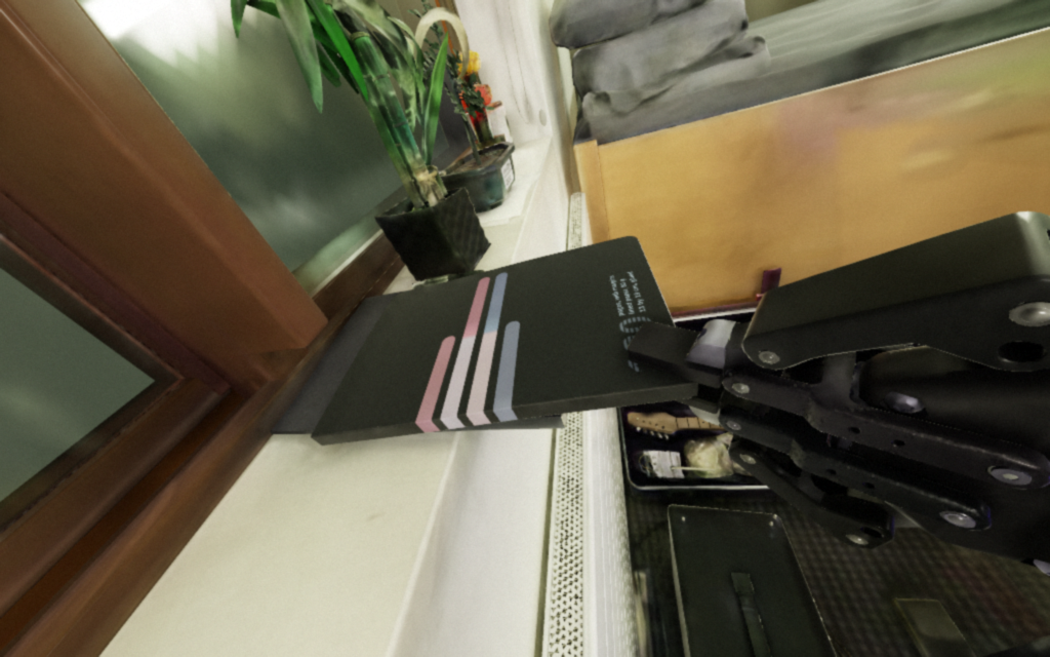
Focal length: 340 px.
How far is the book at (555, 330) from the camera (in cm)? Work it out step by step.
Real size ≈ 19.3 cm
Edges: (355, 357), (670, 315)
Size in pixels = √((670 − 355)² + (357 − 315)²) = 318 px
Distance = focal length × real size / size in pixels = 340 × 19.3 / 318 = 20.6 cm
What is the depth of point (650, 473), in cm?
114.4
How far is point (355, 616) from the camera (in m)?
0.131
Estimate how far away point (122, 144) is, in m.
0.146
